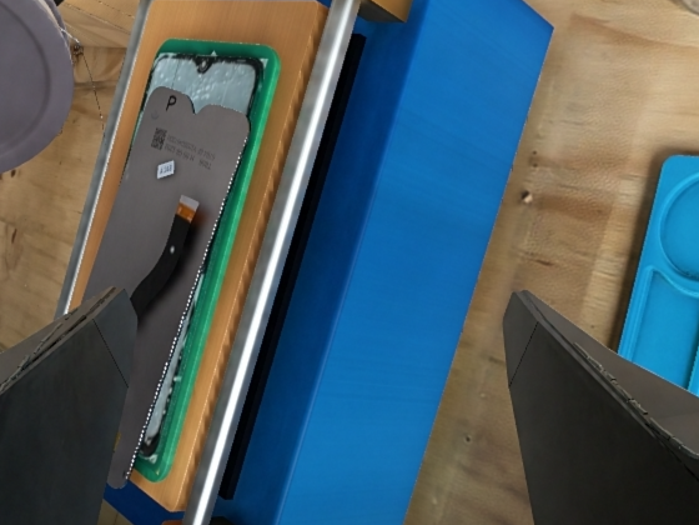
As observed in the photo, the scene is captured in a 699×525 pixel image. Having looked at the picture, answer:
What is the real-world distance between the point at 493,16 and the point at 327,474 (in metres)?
0.19

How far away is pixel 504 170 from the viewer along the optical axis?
344 millimetres

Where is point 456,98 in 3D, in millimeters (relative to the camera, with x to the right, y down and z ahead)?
(42, -64, 310)

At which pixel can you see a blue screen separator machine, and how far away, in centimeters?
[421, 186], 30.7 centimeters

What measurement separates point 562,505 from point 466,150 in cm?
22.1

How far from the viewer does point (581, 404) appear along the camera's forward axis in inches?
4.26

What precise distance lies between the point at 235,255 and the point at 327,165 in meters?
0.05

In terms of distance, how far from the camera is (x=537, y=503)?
0.13 meters

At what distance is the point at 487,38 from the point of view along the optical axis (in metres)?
0.32

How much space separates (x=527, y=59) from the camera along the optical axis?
337mm

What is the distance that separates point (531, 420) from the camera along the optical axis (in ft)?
0.44

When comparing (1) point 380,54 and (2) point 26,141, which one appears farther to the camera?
(1) point 380,54

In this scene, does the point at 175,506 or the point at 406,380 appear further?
the point at 406,380

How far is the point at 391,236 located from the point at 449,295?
0.05 meters

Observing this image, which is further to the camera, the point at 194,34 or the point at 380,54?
the point at 194,34

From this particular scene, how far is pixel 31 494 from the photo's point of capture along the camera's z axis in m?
0.11

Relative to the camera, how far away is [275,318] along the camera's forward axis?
0.31 metres

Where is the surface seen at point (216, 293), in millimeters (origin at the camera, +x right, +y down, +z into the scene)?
(-49, 11, 293)
